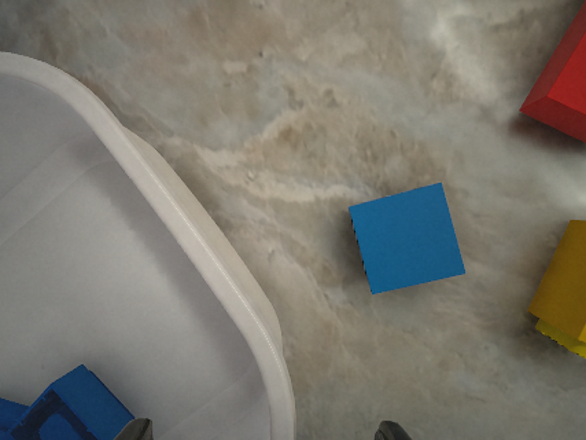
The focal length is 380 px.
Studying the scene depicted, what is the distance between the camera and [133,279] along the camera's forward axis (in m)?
0.17

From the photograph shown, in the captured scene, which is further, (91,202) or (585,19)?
(91,202)

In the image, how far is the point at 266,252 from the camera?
0.16 m

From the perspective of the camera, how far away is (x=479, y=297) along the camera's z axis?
0.15 metres

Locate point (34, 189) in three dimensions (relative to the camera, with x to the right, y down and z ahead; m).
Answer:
(-0.118, -0.014, 0.168)

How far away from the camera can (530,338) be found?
152 mm

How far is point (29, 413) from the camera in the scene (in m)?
0.15

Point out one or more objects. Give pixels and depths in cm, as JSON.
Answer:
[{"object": "blue toy brick", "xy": [390, 257], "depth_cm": 13.3}]

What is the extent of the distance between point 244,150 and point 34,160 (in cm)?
9.0

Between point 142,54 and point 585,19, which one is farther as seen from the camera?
point 142,54

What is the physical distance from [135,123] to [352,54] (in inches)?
3.90

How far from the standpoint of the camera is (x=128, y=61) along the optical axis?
0.547 ft

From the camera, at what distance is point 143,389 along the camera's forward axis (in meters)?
0.17

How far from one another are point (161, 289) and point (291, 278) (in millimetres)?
58

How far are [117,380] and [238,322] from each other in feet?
0.36

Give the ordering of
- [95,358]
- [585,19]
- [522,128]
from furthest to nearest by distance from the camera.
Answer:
1. [95,358]
2. [522,128]
3. [585,19]

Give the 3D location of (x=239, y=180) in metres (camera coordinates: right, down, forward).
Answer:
(-0.023, -0.017, 0.163)

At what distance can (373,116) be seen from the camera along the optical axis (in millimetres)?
155
